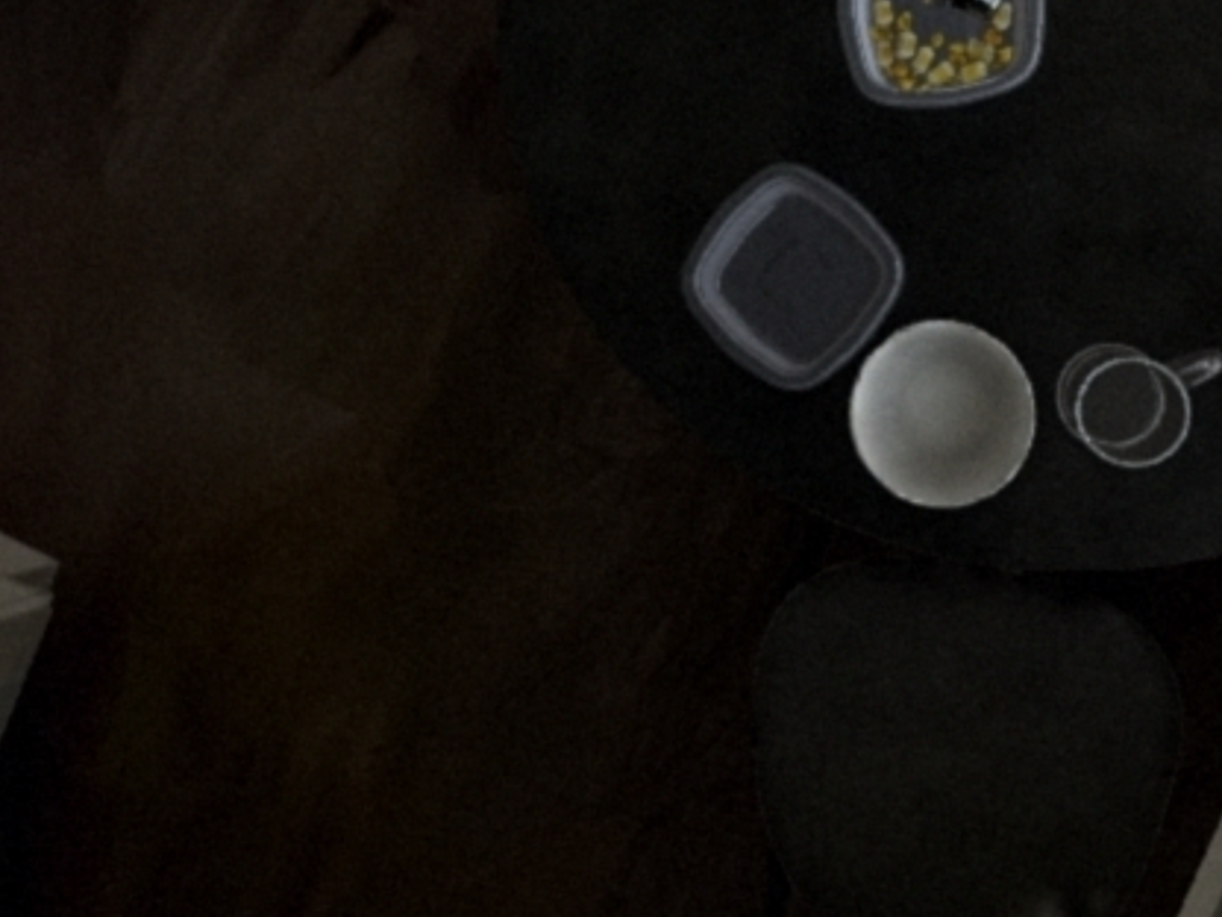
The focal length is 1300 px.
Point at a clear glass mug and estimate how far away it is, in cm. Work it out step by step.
Position in the image: (1103, 401)
Edge pixels: (1136, 466), (1143, 353)
Apparent size = √((1143 - 1136)² + (466 - 353)²) = 113 px
Real size ≈ 9.2 cm
Distance = focal length × real size / apparent size = 1300 × 9.2 / 113 = 105.8 cm
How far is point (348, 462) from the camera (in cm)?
210.9
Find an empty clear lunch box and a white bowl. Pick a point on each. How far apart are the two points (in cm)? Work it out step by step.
Empty clear lunch box: at (776, 292), depth ≈ 123.1 cm
White bowl: at (967, 401), depth ≈ 119.5 cm
Difference in the image plane ≈ 20.1 cm
Depth difference = 123.1 - 119.5 = 3.6 cm
Total distance = √(difference in the image plane² + depth difference²) = √(20.1² + 3.6²) = 20.4 cm
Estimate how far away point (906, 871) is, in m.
1.492
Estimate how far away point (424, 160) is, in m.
2.087
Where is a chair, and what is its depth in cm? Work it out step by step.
Position in the image: (906, 706)
Edge pixels: (766, 834), (1133, 891)
Apparent size = √((1133 - 766)² + (891 - 834)²) = 371 px
Real size ≈ 41.7 cm
Distance = focal length × real size / apparent size = 1300 × 41.7 / 371 = 146.1 cm
